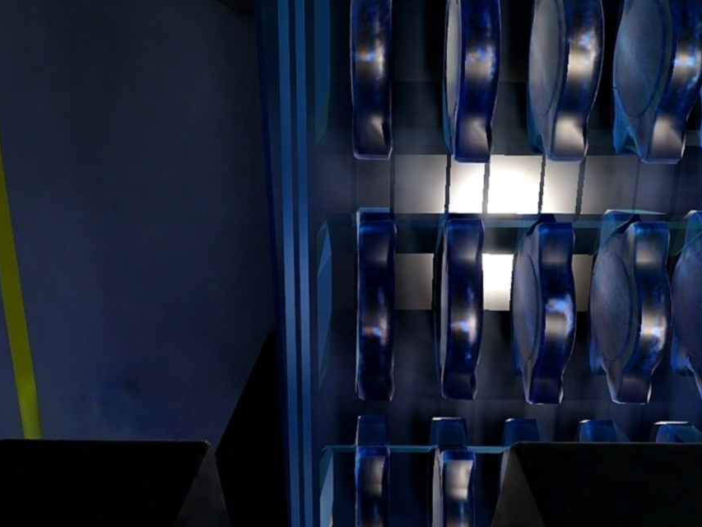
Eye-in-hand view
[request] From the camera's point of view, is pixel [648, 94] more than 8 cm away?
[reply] Yes.
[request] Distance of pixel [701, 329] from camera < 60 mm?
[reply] No.
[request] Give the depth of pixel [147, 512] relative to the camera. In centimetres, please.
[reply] 4.2 cm.
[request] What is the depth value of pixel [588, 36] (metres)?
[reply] 0.118 m.
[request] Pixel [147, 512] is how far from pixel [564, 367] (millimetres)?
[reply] 117 mm.
